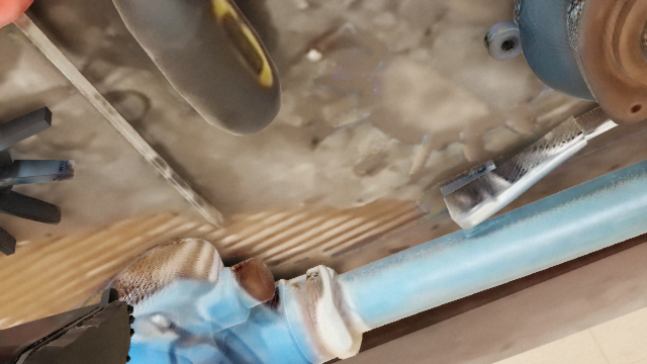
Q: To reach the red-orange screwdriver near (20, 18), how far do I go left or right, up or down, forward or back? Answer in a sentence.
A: Reaching the red-orange screwdriver near (20, 18) means the fingers travel 4 inches left, 1 inch up and 4 inches forward.
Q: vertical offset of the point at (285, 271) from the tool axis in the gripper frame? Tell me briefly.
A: It's 4 inches down.
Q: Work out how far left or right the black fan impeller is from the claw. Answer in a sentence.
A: In the left-right direction, the black fan impeller is displaced from the claw by 5 inches left.
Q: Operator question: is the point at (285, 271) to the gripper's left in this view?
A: yes
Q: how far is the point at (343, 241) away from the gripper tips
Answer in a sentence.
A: The gap from the gripper tips to the point at (343, 241) is around 8 inches.
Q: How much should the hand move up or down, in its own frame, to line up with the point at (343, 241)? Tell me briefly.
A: You'd move 4 inches down.
